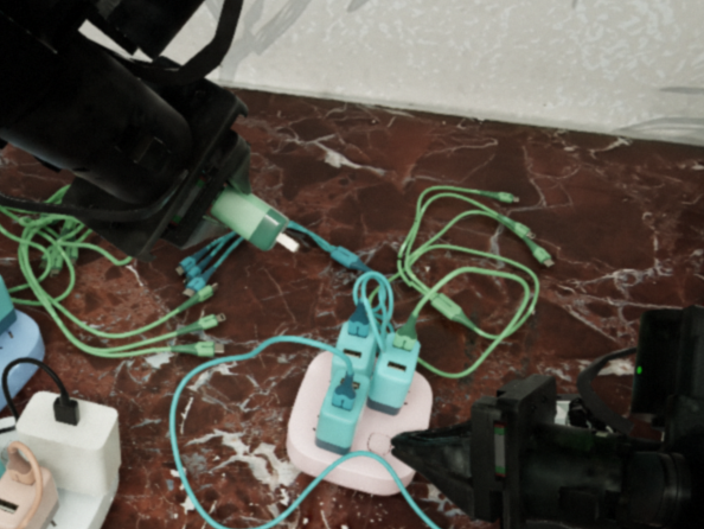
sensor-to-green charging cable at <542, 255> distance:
72.5 centimeters
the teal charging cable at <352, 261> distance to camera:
68.6 centimeters
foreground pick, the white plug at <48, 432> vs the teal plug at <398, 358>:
The white plug
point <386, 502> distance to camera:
55.0 centimeters
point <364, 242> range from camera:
71.9 centimeters
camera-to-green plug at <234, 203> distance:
50.5 centimeters
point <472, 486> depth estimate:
45.5 centimeters
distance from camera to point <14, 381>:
55.7 centimeters
